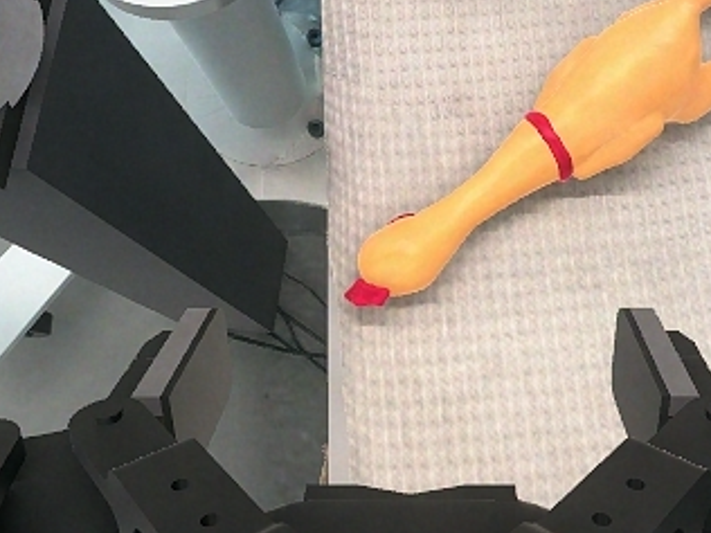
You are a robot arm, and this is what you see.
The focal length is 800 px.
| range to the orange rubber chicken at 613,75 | 43.2 centimetres |
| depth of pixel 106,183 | 63.1 centimetres |
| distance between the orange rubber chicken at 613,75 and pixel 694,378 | 32.4 centimetres |
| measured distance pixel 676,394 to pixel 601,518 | 4.2 centimetres |
